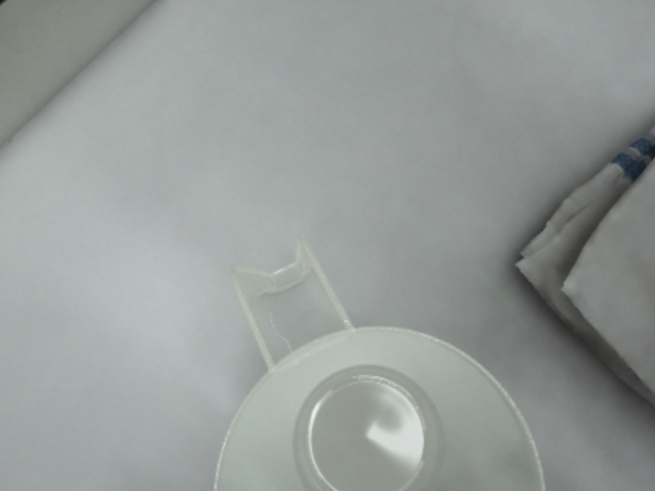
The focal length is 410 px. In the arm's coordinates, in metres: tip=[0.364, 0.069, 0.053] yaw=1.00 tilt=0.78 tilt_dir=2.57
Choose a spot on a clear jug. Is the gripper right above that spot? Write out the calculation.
Clear jug: pixel (411, 457)
Going straight down, the gripper lands at: (365, 441)
Offset right in the image ≈ 0.021 m
Offset up in the image ≈ -0.007 m
Image right, in the arm's axes = (cos(yaw), sin(yaw)) = (cos(1.00), sin(1.00)) = (0.540, 0.841)
Image up, in the arm's axes = (-sin(yaw), cos(yaw)) = (-0.841, 0.540)
Move = offset right × image right + offset up × image up = 0.021 × (0.540, 0.841) + (-0.007) × (-0.841, 0.540) = (0.017, 0.014) m
New position = tip + move = (0.364, 0.069) + (0.017, 0.014) = (0.381, 0.083) m
Length of the move = √(0.017² + 0.014²) = 0.022 m
Lined up (within 0.02 m)? 0.022 ≥ 0.02, so no
